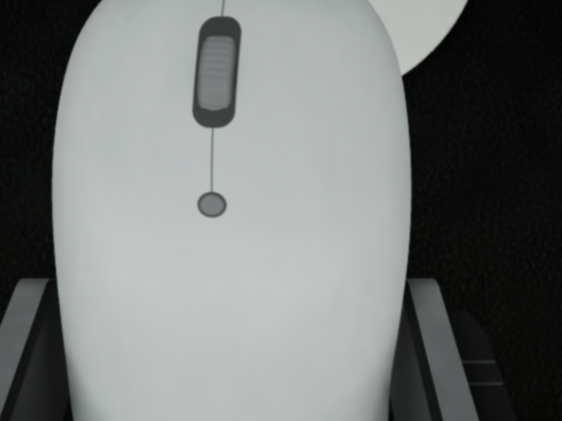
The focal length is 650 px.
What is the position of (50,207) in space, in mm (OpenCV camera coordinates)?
(-88, -1, 247)

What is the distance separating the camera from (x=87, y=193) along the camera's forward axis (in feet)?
0.326

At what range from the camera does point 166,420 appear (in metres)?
0.099

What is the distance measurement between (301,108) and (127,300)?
3.9 centimetres

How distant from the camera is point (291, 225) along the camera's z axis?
0.098m

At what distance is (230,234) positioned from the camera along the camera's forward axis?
3.84 inches

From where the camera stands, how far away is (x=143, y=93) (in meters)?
0.101

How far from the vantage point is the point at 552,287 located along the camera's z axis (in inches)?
10.18

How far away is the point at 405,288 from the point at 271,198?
0.099ft

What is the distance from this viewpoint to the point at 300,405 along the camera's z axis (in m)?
0.099

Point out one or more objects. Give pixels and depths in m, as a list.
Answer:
- white mouse (289, 119): 0.101 m

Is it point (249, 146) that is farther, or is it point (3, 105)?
point (3, 105)

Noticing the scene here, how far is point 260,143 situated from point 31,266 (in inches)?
7.07

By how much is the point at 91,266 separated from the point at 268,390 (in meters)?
0.032

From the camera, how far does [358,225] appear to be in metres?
0.099

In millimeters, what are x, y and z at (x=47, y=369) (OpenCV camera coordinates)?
(-38, 26, 106)

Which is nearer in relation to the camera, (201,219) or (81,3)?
(201,219)
